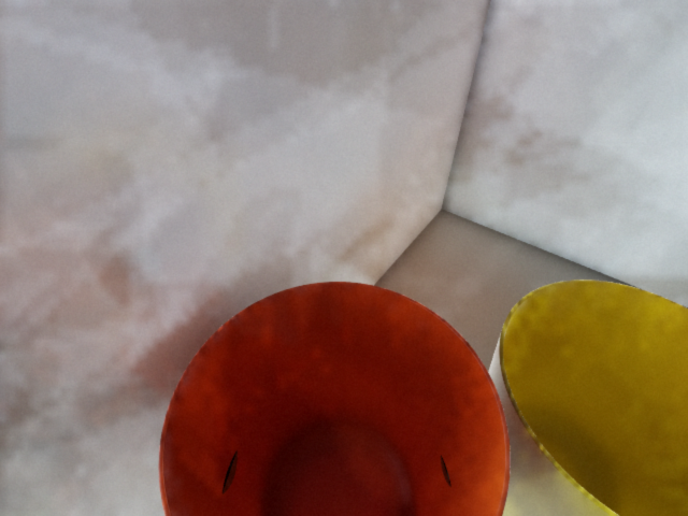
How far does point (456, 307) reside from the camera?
228 millimetres

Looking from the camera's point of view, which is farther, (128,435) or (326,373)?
(326,373)

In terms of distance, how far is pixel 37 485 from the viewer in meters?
0.094

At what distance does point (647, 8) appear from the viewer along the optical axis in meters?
0.167

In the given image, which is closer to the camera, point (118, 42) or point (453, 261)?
point (118, 42)

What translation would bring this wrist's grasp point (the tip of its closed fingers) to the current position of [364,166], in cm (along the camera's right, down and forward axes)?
(1.1, -10.9, 2.7)

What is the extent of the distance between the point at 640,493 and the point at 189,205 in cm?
18.6

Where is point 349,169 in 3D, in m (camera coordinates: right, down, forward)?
(0.002, -0.036, 0.154)

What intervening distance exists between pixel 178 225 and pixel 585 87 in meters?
0.211

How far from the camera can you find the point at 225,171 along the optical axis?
100 mm

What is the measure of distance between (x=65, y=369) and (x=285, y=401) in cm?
7.5

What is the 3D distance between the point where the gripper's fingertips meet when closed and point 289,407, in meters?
0.024

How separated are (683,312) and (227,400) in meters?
0.147

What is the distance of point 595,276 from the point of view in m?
0.247

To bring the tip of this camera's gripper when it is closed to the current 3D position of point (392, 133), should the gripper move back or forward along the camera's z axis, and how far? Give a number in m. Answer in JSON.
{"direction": "forward", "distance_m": 0.036}

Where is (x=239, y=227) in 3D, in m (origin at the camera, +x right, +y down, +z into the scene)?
(-0.031, -0.009, 0.114)

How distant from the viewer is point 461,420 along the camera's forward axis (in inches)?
4.22

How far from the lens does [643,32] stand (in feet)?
0.566

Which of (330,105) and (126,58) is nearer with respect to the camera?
(126,58)

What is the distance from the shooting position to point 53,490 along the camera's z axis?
98 mm

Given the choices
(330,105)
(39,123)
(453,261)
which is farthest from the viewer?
(453,261)

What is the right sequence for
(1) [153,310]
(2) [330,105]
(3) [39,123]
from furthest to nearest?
(2) [330,105]
(1) [153,310]
(3) [39,123]

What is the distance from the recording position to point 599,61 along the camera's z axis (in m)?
0.188

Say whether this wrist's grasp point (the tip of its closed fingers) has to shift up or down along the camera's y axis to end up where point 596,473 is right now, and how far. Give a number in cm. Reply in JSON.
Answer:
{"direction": "down", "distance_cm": 2.2}

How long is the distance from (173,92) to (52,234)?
0.120ft

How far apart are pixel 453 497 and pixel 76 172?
0.120 m

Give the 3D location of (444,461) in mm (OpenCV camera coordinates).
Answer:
(31, 63, 118)
